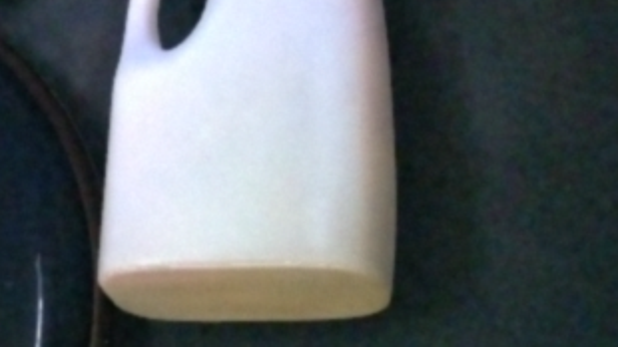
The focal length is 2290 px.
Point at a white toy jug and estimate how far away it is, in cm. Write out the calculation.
Pixel: (248, 118)
Edges: (113, 88), (390, 88)
Apparent size = 390 − 113 = 277 px
Physical size ≈ 4.0 cm
Distance from the camera = focal length × physical size ÷ apparent size = 2290 × 4.0 ÷ 277 = 33.1 cm
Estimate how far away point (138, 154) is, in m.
0.326
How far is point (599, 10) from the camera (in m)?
0.340
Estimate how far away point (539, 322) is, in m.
0.325
